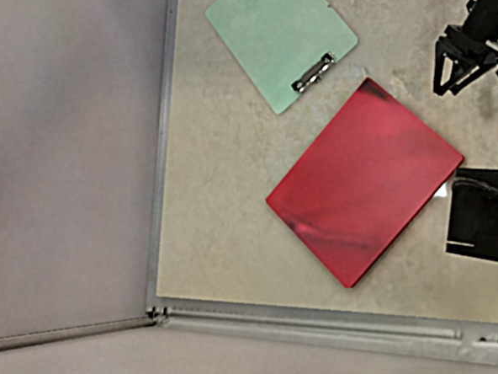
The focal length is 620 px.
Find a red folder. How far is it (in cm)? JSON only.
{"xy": [334, 219], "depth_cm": 112.2}
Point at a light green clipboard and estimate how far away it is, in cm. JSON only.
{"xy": [296, 30], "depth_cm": 124.6}
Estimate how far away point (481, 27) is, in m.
0.900
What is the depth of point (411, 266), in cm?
106.7
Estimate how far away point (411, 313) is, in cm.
105.3
